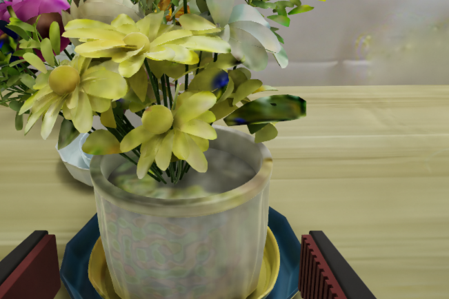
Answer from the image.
The distance from the camera to the spot at (374, 195) comes out to 0.32 meters.
The distance from the camera to the ribbed flowerpot near (148, 183) comes out to 0.20 meters.
The distance from the camera to the spot at (168, 265) comes out to 0.18 meters.
Before approaching the ribbed flowerpot near (148, 183), the arm must first move 0.02 meters to the left and 0.01 meters up.
Depth aside, aligning with the spot at (168, 265) needs a move of 0.01 meters to the left and 0.02 meters down.
